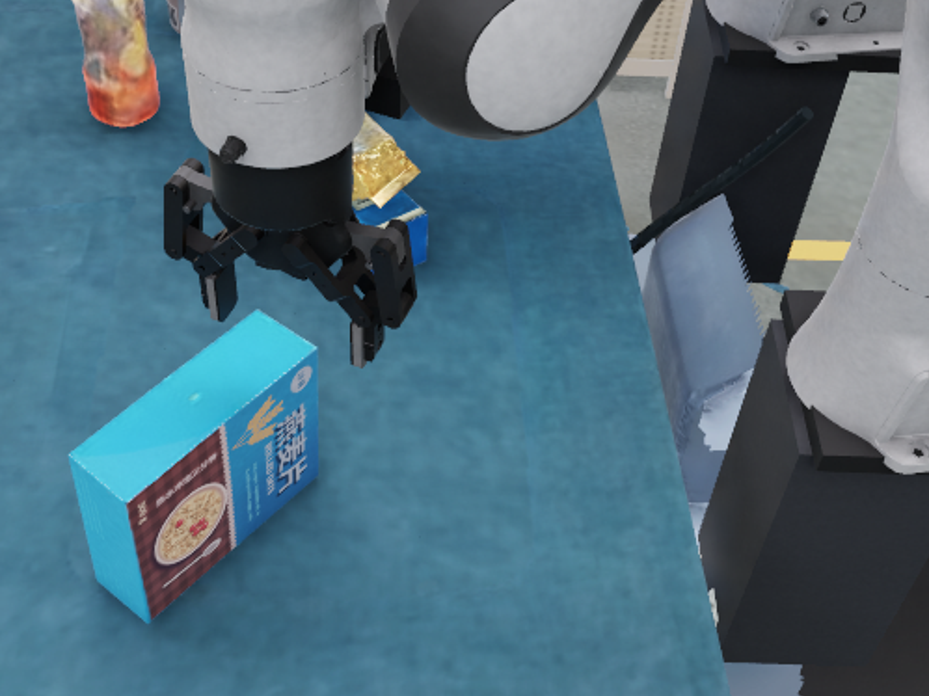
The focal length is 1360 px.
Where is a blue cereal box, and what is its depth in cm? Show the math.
Pixel: (237, 402)
Endpoints: (91, 554), (318, 356)
Apparent size = √((318 − 91)² + (554 − 356)²) = 301 px
Physical size ≈ 19.2 cm
Distance = focal length × physical size ÷ apparent size = 1360 × 19.2 ÷ 301 = 86.8 cm
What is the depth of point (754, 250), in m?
1.549
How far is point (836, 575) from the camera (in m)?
1.140
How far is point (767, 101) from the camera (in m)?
1.392
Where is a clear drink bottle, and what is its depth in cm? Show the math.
Pixel: (118, 99)
Endpoints: (76, 18), (144, 11)
Apparent size = √((144 − 76)² + (18 − 11)²) = 68 px
Physical size ≈ 5.7 cm
Distance = focal length × physical size ÷ apparent size = 1360 × 5.7 ÷ 68 = 114.0 cm
